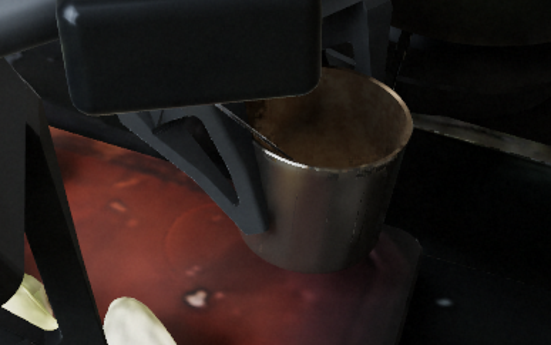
1. Compute the depth of the spot at (40, 248) in camera coordinates.
274 millimetres
2. From where this photo was taken, how far away is the spot at (540, 54)?
718 millimetres
3. Could you tell me how far apart the spot at (540, 54) and the spot at (434, 29) really are?
115 millimetres
4. Could you estimate how far the spot at (339, 322) is from the camera?
531 millimetres
5. If I'm looking through this camera, how far away is the spot at (434, 164)?
665 millimetres
6. Let me know the depth of the spot at (420, 146).
677 millimetres
7. Camera-to-spot at (434, 29) range?
635 millimetres
